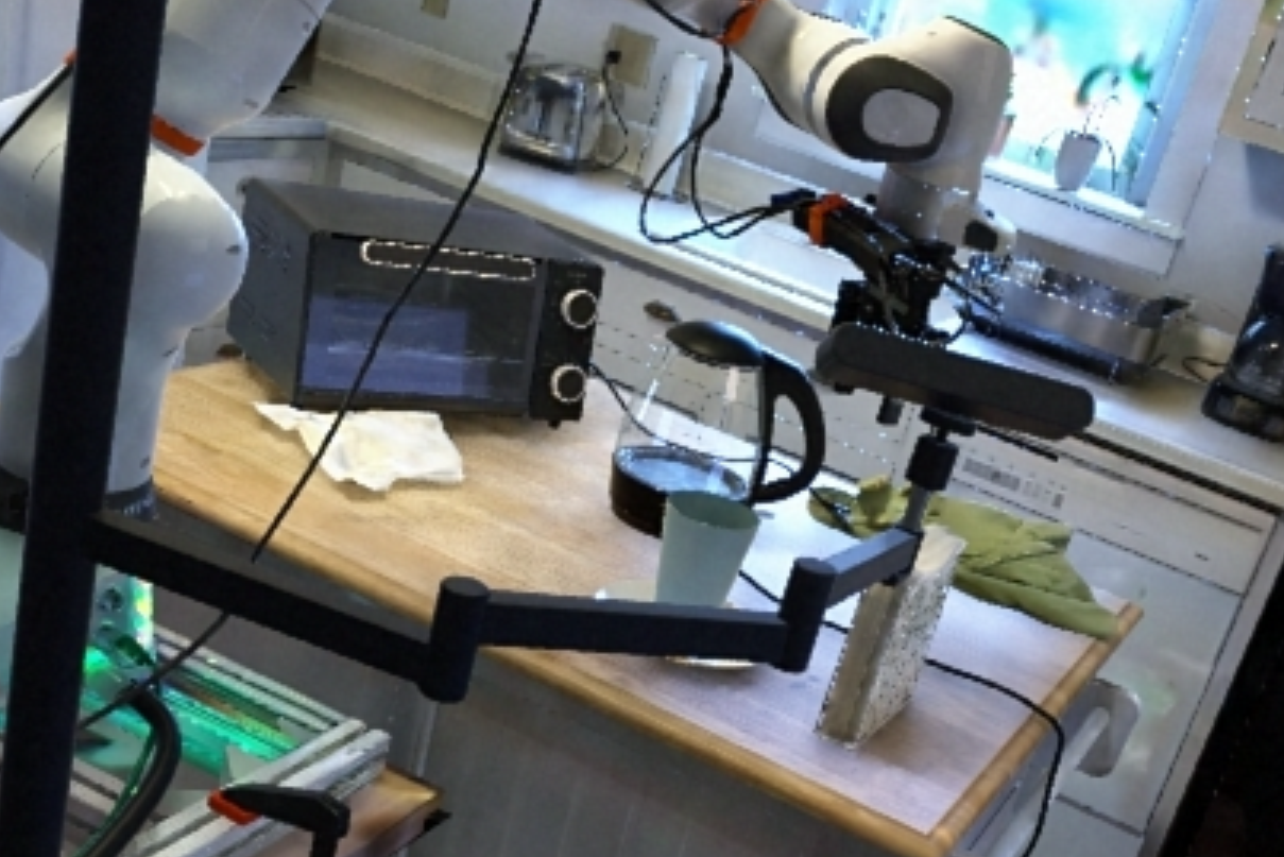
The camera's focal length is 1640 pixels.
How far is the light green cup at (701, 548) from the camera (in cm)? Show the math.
True size ≈ 7.7 cm
Edge pixels: (660, 544), (744, 554)
Apparent size = √((744 - 660)² + (554 - 544)²) = 85 px
Depth = focal length · true size / apparent size = 1640 · 7.7 / 85 = 148.6 cm
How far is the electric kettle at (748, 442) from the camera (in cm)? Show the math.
True size ≈ 21.6 cm
Edge pixels: (627, 407), (821, 463)
Apparent size = √((821 - 627)² + (463 - 407)²) = 202 px
Depth = focal length · true size / apparent size = 1640 · 21.6 / 202 = 175.4 cm
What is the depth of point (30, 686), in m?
0.824
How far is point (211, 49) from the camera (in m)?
1.096
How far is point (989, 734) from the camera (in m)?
1.535
